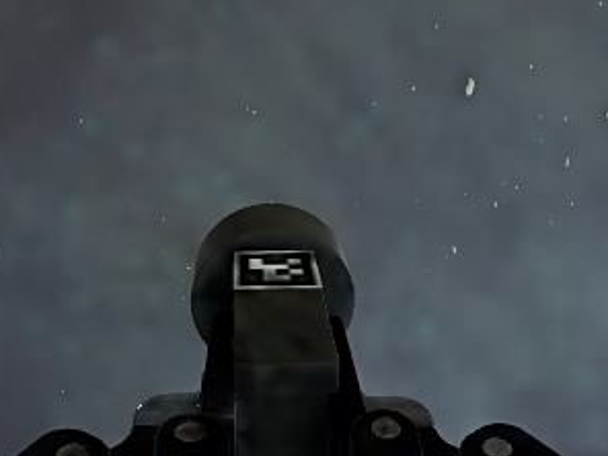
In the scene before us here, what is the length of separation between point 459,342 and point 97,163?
168 millimetres

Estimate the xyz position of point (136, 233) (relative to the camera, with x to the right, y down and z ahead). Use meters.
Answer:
(-0.064, 0.002, 0.241)

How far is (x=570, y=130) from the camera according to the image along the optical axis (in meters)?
0.240

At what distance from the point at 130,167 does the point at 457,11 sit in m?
0.132

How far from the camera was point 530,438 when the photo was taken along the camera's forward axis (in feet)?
0.321

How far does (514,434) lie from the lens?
0.325ft

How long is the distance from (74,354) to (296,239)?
15.1 cm

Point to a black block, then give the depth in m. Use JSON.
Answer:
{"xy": [255, 280], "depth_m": 0.140}

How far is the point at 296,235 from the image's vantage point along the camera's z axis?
15.4cm

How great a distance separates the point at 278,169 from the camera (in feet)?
0.775

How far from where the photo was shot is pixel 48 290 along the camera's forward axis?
24.6 cm

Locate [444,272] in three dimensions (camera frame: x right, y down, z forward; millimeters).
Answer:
(58, 18, 259)

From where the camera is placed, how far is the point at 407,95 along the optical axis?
0.230 meters

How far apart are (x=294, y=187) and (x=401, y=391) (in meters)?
0.108

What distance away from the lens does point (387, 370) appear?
0.275 meters
